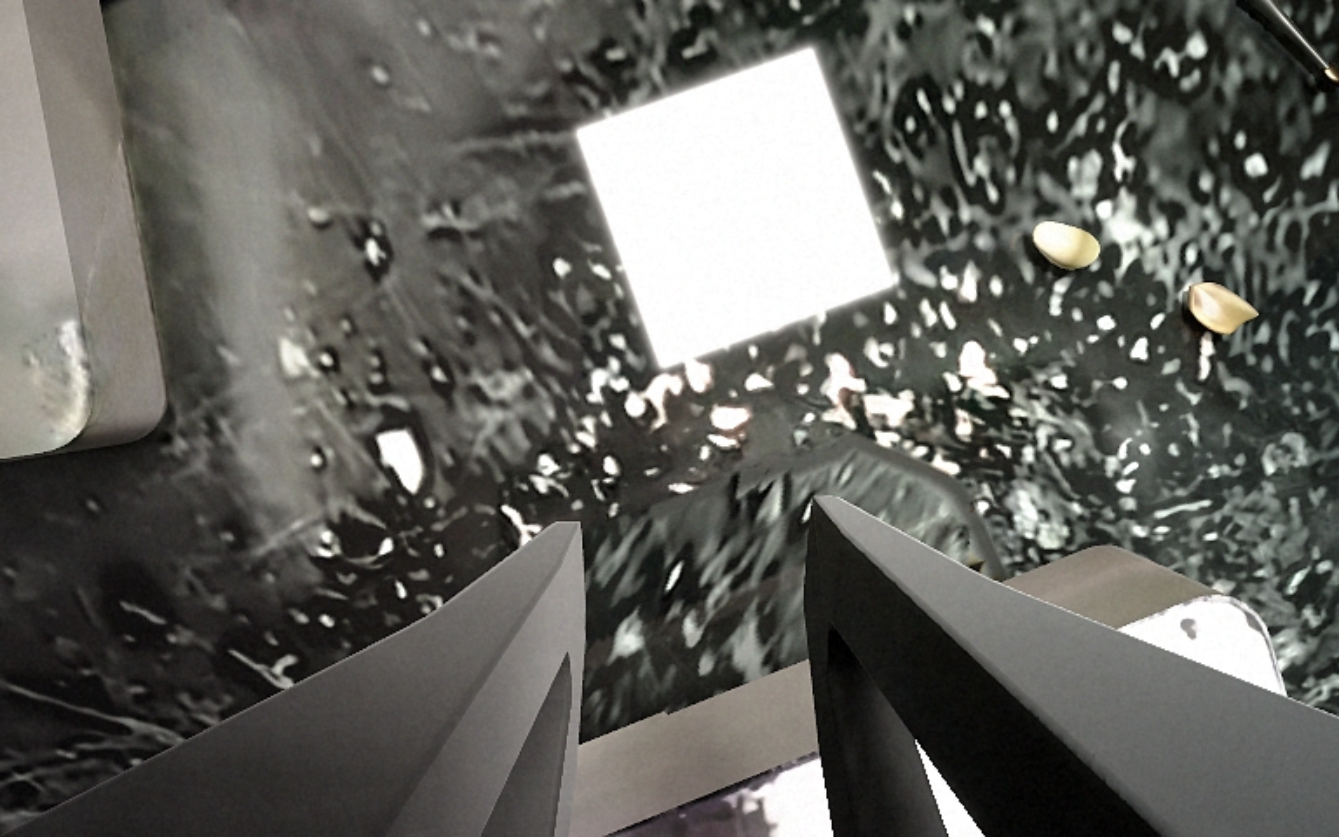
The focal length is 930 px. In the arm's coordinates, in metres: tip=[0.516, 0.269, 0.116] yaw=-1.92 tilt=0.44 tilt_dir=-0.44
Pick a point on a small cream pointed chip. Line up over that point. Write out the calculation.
Small cream pointed chip: pixel (1217, 307)
Spot straight below the gripper: (667, 487)
Gap right in the image ≈ 0.102 m
Gap up in the image ≈ 0.034 m
Image right, in the arm's axes = (cos(yaw), sin(yaw)) = (cos(-1.92), sin(-1.92)) = (-0.342, -0.940)
Image up, in the arm's axes = (-sin(yaw), cos(yaw)) = (0.940, -0.342)
Move = gap right × image right + gap up × image up = 0.102 × (-0.342, -0.940) + 0.034 × (0.940, -0.342) = (-0.003, -0.108) m
Goal = tip + move = (0.516, 0.269) + (-0.003, -0.108) = (0.513, 0.161) m
Distance to move = √((-0.003)² + (-0.108)²) = 0.108 m
Lined up to begin with (within 0.02 m)? 0.108 ≥ 0.02, so no
